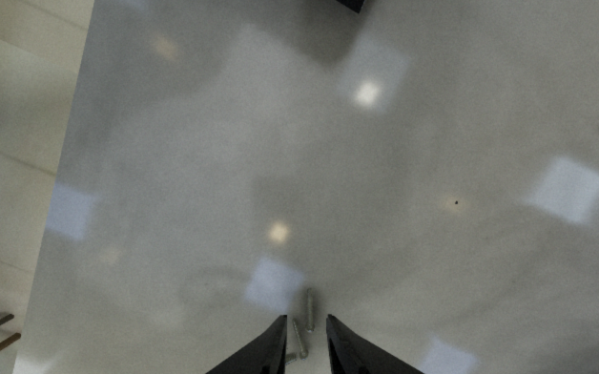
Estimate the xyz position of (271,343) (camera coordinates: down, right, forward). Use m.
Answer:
(0.069, -0.012, 0.080)

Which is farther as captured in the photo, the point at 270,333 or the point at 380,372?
the point at 270,333

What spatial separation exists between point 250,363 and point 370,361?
0.04m

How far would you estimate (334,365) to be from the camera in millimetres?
100

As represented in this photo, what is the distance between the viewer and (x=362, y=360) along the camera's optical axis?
67mm

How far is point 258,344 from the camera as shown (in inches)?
3.11

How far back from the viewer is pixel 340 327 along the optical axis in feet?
0.33

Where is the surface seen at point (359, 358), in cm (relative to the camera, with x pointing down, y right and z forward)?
(6.5, 2.3, 6.9)

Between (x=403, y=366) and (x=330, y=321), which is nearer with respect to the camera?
(x=403, y=366)

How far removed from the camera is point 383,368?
62 mm

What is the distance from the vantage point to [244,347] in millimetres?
76

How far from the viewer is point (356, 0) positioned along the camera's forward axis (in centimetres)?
8.9

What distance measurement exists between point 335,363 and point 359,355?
0.04 metres

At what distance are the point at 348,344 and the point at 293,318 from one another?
0.08m

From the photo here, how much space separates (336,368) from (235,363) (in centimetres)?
6.6

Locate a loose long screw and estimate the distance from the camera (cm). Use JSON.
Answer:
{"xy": [310, 326], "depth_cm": 13.9}

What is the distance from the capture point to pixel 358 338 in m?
0.09
